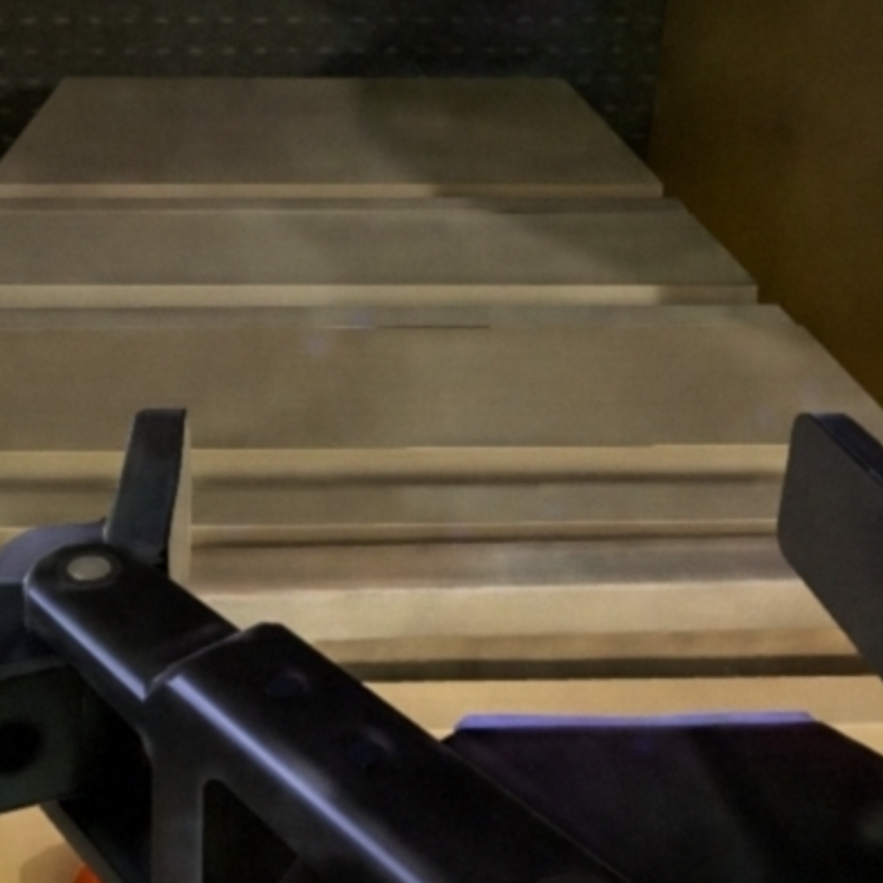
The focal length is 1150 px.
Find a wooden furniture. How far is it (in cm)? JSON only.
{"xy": [329, 147], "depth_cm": 71.0}
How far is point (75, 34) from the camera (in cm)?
94.7
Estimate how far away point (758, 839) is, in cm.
8.2
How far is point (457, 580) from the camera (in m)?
0.319
